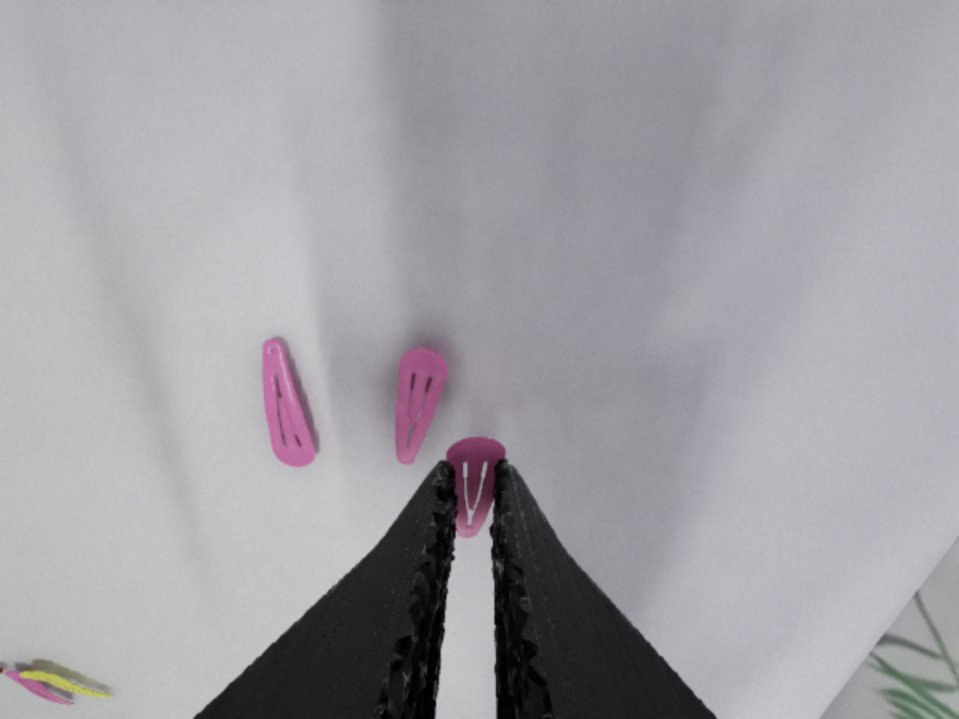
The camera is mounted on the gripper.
how far do my fingers have to go to hit the yellow hair clip at (38,674), each way
[1] 0.227m right / 0.171m down / 0.025m forward
[2] 0.227m left / 0.171m up / 0.025m forward
[3] 0.227m right / 0.171m up / 0.025m forward
[4] 0.227m left / 0.171m down / 0.025m forward
4
Exercise: find the lateral displacement from the fingertips to the pink hair clip at (294,426).
[1] 0.054m right
[2] 0.054m left
2
